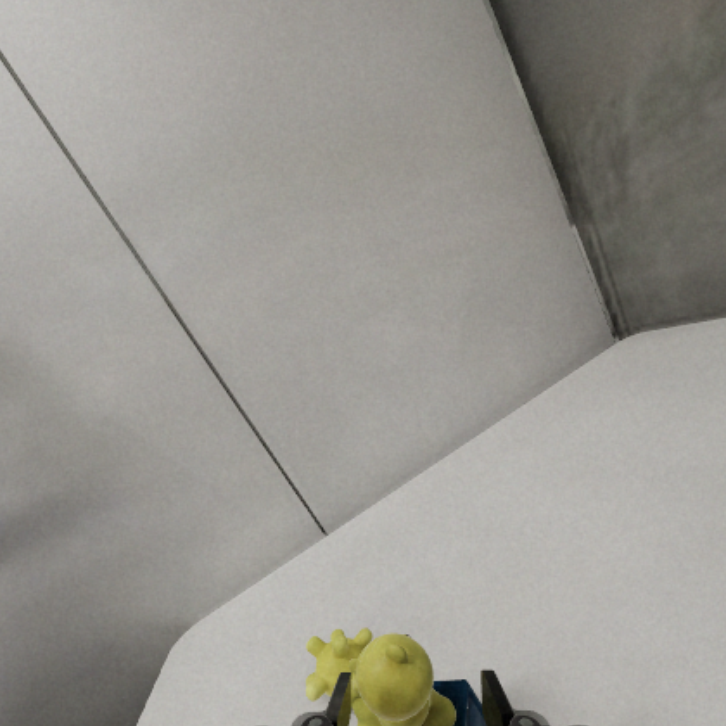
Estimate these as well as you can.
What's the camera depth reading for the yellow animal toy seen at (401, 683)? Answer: 146 mm
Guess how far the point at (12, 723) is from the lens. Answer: 522 mm
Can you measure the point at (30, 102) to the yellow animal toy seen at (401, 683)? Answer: 866 mm
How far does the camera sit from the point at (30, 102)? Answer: 657 mm
